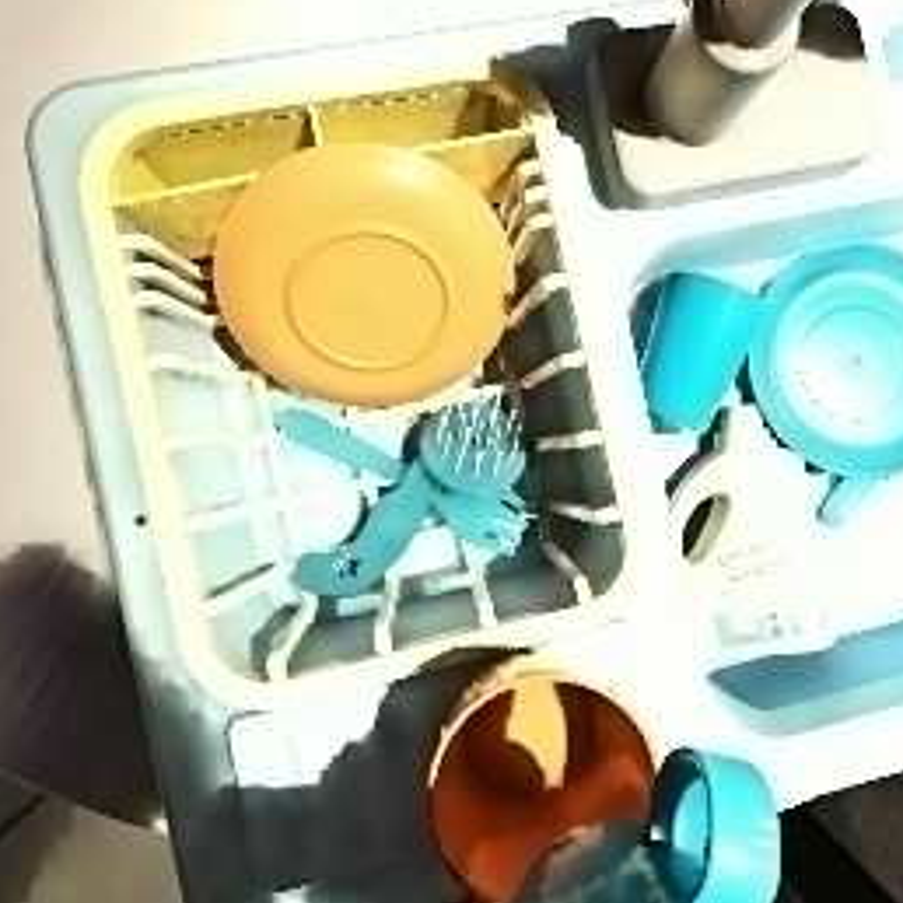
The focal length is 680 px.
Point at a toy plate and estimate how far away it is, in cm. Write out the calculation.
Position in the image: (393, 313)
Edge pixels: (214, 273), (514, 273)
Size in pixels = 514 − 214 = 300 px
Physical size ≈ 9.6 cm
Distance = focal length × physical size ÷ size in pixels = 680 × 9.6 ÷ 300 = 21.8 cm
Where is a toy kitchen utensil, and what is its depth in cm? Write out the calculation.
Position in the image: (470, 467)
Edge pixels: (327, 594), (512, 409)
Size in pixels = √((512 − 327)² + (594 − 409)²) = 262 px
Physical size ≈ 9.7 cm
Distance = focal length × physical size ÷ size in pixels = 680 × 9.7 ÷ 262 = 25.2 cm
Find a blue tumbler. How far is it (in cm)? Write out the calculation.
Position in the image: (677, 383)
Edge pixels: (673, 426), (722, 280)
Size in pixels = √((722 − 673)² + (426 − 280)²) = 154 px
Physical size ≈ 5.5 cm
Distance = focal length × physical size ÷ size in pixels = 680 × 5.5 ÷ 154 = 24.3 cm
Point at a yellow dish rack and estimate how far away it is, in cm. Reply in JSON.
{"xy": [446, 117], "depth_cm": 22.7}
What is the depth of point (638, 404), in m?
0.217
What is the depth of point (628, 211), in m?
0.218
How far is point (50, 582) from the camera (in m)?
0.289
